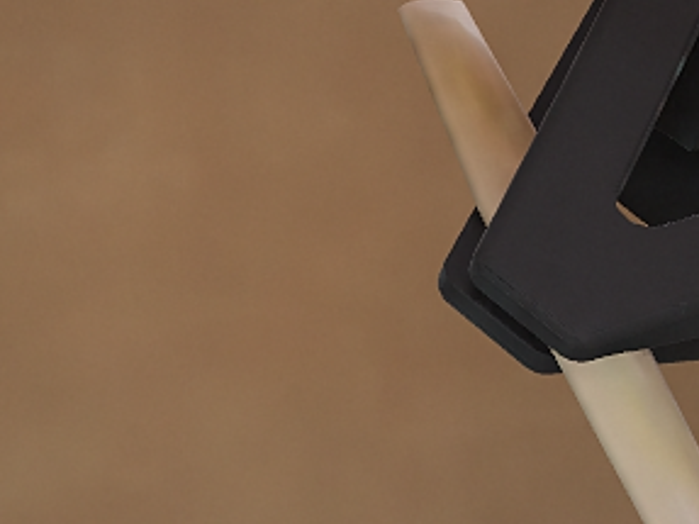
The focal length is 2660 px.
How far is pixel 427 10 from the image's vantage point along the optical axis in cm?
28.1

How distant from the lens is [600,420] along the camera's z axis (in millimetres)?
246

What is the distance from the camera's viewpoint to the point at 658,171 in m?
0.34

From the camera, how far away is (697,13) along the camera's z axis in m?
0.27

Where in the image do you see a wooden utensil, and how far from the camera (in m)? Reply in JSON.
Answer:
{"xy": [646, 452], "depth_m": 0.244}

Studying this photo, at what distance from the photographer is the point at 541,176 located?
0.849ft

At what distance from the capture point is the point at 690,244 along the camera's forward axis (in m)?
0.26

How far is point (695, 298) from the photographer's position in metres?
0.25

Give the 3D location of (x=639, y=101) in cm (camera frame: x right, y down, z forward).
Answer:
(2.9, -1.6, 26.6)

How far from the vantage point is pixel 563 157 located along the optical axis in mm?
261

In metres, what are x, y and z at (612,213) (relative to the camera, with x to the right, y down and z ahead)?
(0.025, -0.005, 0.257)

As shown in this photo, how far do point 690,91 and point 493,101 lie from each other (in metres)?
0.04
